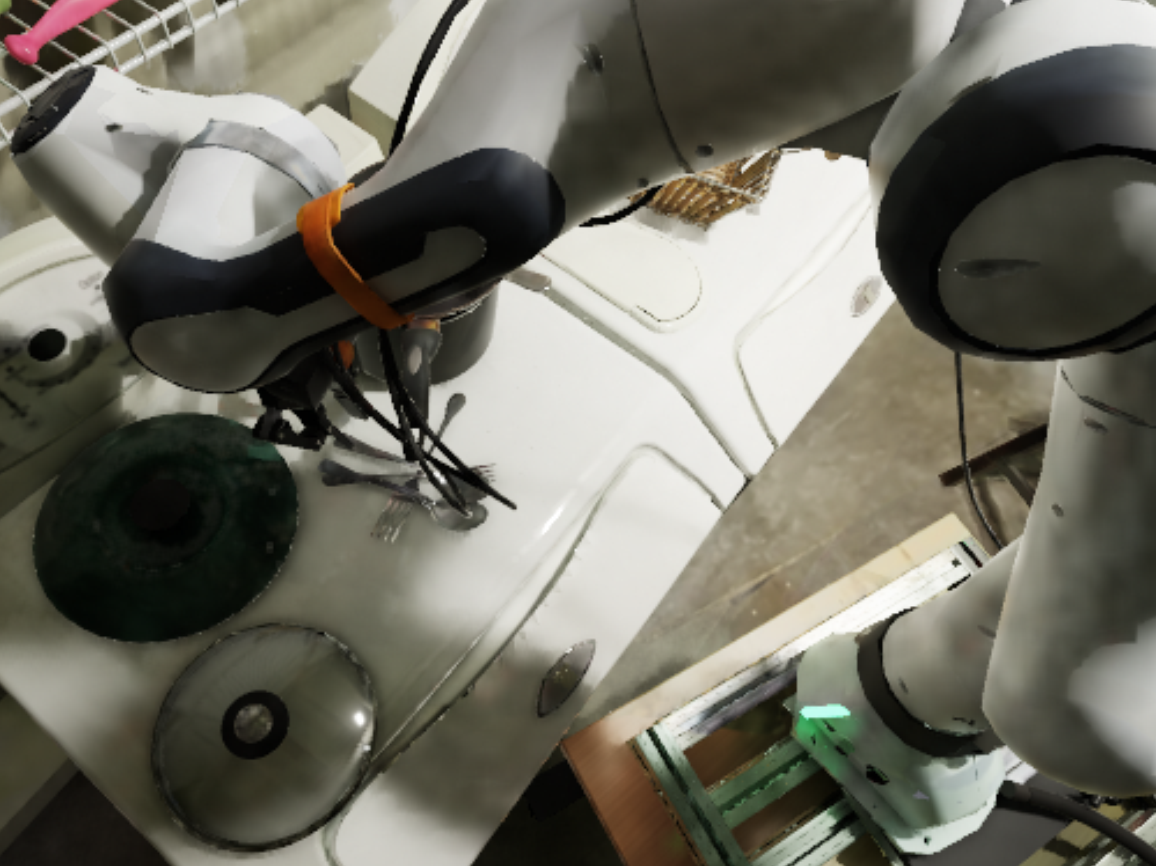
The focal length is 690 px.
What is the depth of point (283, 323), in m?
0.348
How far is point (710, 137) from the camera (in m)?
0.283
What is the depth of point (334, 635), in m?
0.654
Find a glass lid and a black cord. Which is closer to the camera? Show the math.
Glass lid: at (297, 765), depth ≈ 57.9 cm
Black cord: at (1085, 816), depth ≈ 69.8 cm
Depths: 57.9 < 69.8
Closer: glass lid
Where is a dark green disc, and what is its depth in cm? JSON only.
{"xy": [209, 524], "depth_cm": 67.2}
